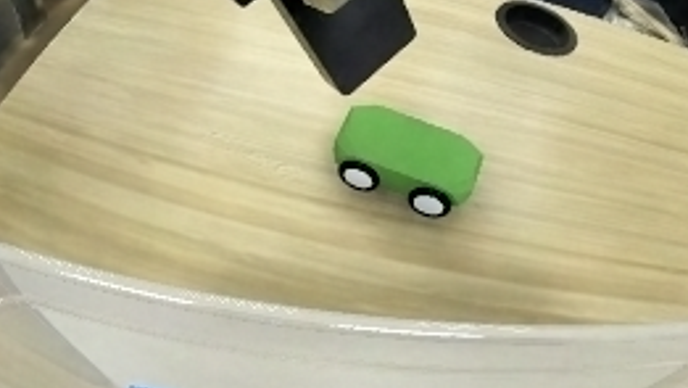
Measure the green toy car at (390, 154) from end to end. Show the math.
Actual size ≈ 9.6 cm
Endpoints: (337, 134), (474, 187)
Size in the image = √((474 − 337)² + (187 − 134)²) = 147 px
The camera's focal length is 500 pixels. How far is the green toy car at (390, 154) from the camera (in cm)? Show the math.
Depth = focal length × actual size / size in the image = 500 × 9.6 / 147 = 32.7 cm
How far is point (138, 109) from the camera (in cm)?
35.2
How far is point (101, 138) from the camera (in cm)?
32.7
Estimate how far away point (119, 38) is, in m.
0.40
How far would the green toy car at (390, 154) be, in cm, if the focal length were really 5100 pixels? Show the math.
Depth = focal length × actual size / size in the image = 5100 × 9.6 / 147 = 333.1 cm
